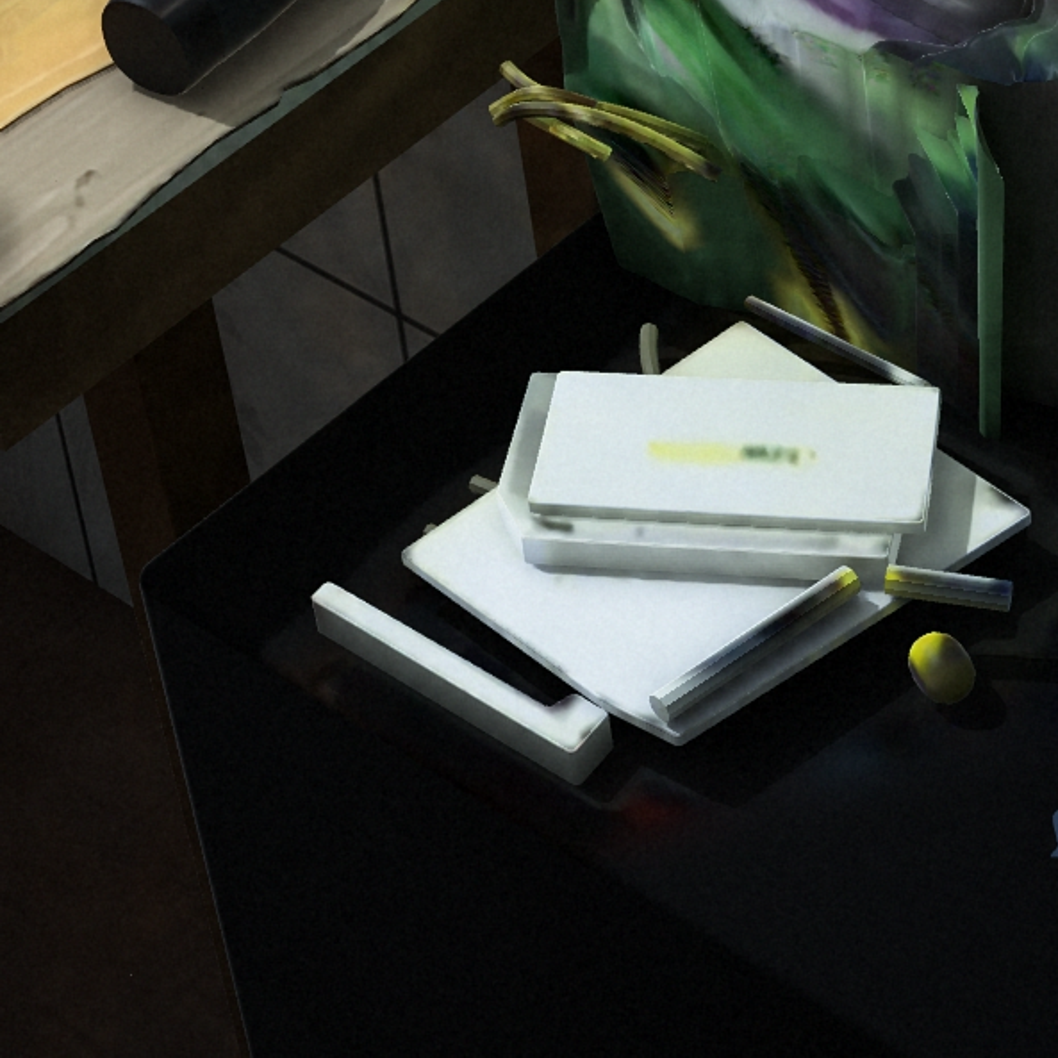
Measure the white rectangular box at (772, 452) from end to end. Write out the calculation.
Physical size: about 15.4 cm
Edges: (542, 440), (934, 461)
Size in pixels = sqrt((934 - 542)^2 + (461 - 440)^2) = 393 px
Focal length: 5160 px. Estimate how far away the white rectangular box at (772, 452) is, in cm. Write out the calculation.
Distance = focal length * physical size / size in pixels = 5160 * 15.4 / 393 = 202.2 cm
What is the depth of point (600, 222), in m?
2.167
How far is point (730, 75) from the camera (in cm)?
202.9
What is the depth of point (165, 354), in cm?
212.0
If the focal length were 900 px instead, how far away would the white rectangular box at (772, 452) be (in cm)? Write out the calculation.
Distance = focal length * physical size / size in pixels = 900 * 15.4 / 393 = 35.3 cm
